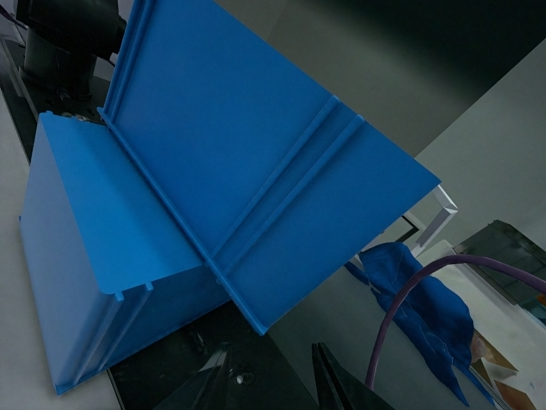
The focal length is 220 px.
Of the crumpled blue cloth at (439, 340) and the blue bin at (85, 236), which has the smaller depth?
Answer:
blue bin
I'm trying to tell which is farther from the camera, the spot at (454, 384) or the spot at (208, 5).
Answer:
spot at (454, 384)
Under 10 cm from the camera, the spot at (45, 254)? Yes or no?
Answer:
no
